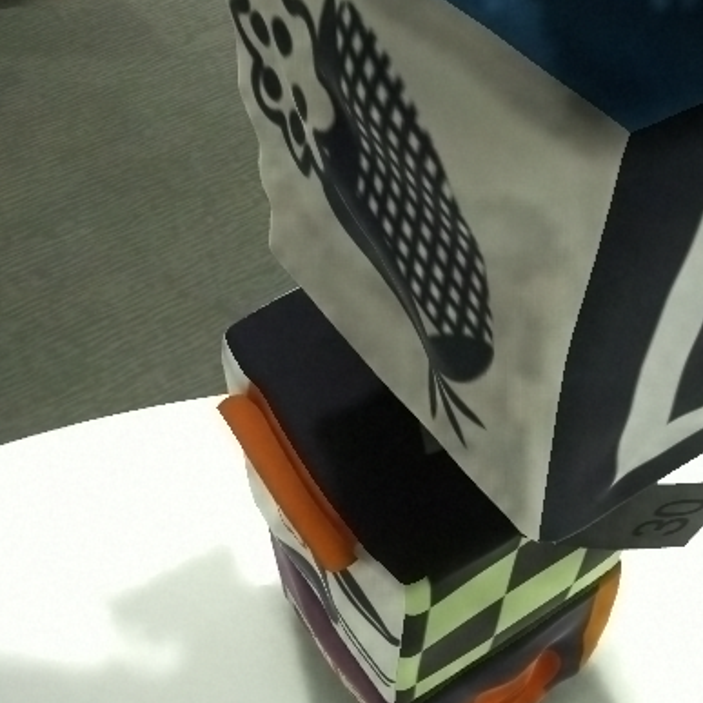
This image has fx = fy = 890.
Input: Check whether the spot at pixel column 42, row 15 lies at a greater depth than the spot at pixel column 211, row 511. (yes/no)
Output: Yes.
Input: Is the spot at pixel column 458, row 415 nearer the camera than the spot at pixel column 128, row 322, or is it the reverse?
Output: Pretty sure it's the spot at pixel column 458, row 415.
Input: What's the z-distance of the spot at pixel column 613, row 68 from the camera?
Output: That's 7.9cm.
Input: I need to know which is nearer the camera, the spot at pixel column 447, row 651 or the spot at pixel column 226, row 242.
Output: The spot at pixel column 447, row 651, by the look of it.
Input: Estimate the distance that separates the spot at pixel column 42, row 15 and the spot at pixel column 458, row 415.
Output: It comes to 200.4cm.
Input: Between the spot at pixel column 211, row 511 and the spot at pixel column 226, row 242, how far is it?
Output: approx 114.1cm
